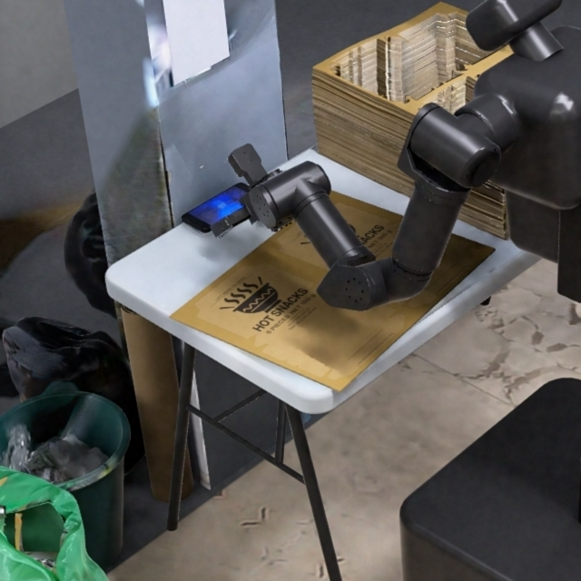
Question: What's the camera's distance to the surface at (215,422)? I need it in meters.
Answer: around 3.32 meters

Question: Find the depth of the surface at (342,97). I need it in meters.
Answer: around 3.35 meters

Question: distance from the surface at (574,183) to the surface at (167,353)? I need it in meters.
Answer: around 1.15 meters

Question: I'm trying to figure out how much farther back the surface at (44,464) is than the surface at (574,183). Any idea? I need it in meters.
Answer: around 0.85 meters

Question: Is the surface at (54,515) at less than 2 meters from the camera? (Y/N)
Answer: N

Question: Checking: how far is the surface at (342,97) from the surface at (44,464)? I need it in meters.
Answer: around 1.01 meters

